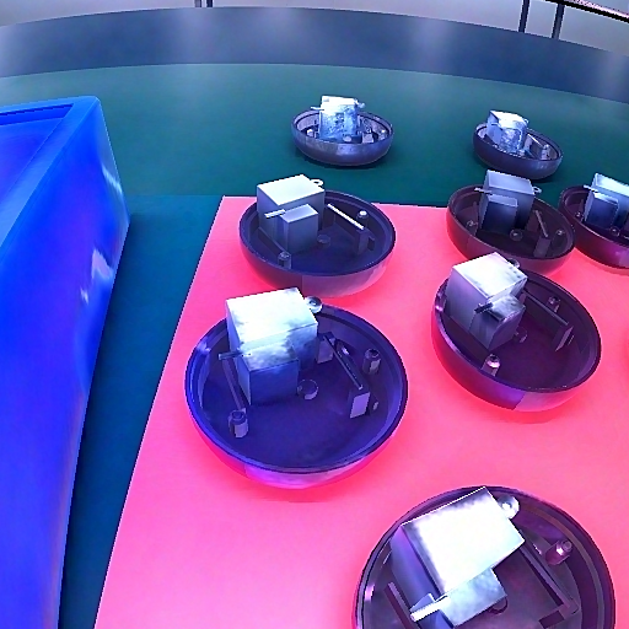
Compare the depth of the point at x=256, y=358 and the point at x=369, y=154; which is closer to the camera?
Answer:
the point at x=256, y=358
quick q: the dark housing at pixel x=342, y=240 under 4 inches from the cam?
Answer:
no
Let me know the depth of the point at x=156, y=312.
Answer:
about 7.1 inches
